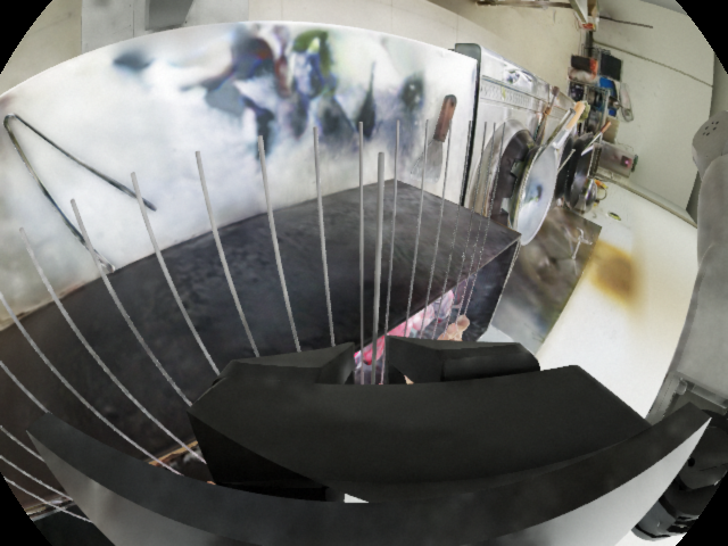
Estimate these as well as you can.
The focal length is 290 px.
(1) Tell me the distance between the meat skewer located at <379, 170> and point <430, 145>. Roughly is fine.
Solution: 0.51 m
(2) I'd like the distance from the camera to the meat skewer located at <379, 170>. Roughly is fine.
Solution: 0.06 m
(3) Need the farther of point <191, 397> and point <601, 421> from the camera.
Solution: point <191, 397>
